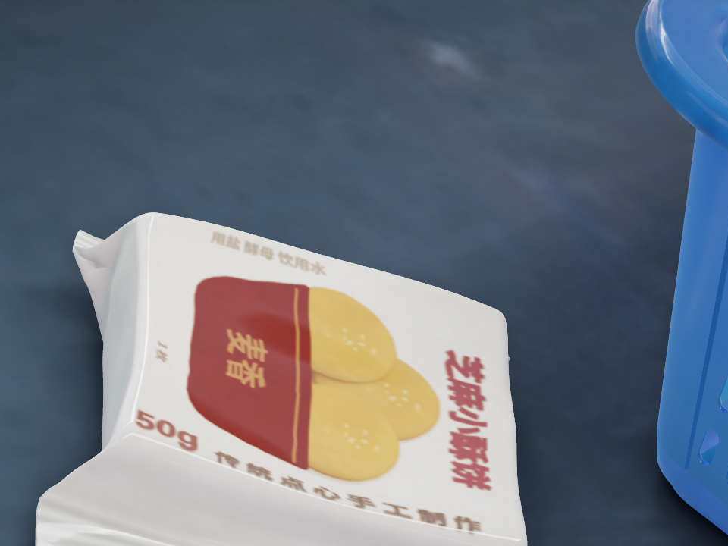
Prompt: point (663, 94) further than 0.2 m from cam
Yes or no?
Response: Yes

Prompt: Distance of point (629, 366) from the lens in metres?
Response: 0.635 m

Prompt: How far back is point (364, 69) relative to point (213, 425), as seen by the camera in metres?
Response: 0.183 m

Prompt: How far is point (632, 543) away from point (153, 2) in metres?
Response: 0.197 m

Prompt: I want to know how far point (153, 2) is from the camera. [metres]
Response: 0.694 m

